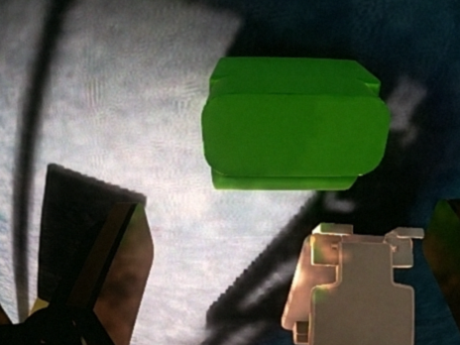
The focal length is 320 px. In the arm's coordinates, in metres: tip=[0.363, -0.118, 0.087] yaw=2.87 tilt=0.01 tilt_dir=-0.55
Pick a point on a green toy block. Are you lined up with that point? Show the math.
Green toy block: at (340, 132)
Spot straight below the gripper: (285, 150)
Gap right in the picture ≈ 0.016 m
Gap up in the picture ≈ 0.018 m
Picture right, in the arm's axes = (cos(yaw), sin(yaw)) = (cos(2.87), sin(2.87)) = (-0.963, 0.268)
Picture up, in the arm's axes = (-sin(yaw), cos(yaw)) = (-0.268, -0.963)
Move = gap right · picture right + gap up · picture up = 0.016 · (-0.963, 0.268) + 0.018 · (-0.268, -0.963) = (-0.020, -0.013) m
Goal = tip + move = (0.363, -0.118) + (-0.020, -0.013) = (0.343, -0.131) m
Length of the move = √((-0.020)² + (-0.013)²) = 0.024 m
Lined up (within 0.02 m)? 0.024 ≥ 0.02, so no
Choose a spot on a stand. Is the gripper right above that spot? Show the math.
Stand: at (334, 273)
Spot straight below the gripper: (285, 150)
Gap right in the picture ≈ 0.043 m
Gap up in the picture ≈ -0.109 m
Picture right, in the arm's axes = (cos(yaw), sin(yaw)) = (cos(2.87), sin(2.87)) = (-0.963, 0.268)
Picture up, in the arm's axes = (-sin(yaw), cos(yaw)) = (-0.268, -0.963)
Move = gap right · picture right + gap up · picture up = 0.043 · (-0.963, 0.268) + (-0.109) · (-0.268, -0.963) = (-0.012, 0.116) m
Goal = tip + move = (0.363, -0.118) + (-0.012, 0.116) = (0.351, -0.002) m
Length of the move = √((-0.012)² + 0.116²) = 0.117 m
Lined up (within 0.02 m)? 0.117 ≥ 0.02, so no
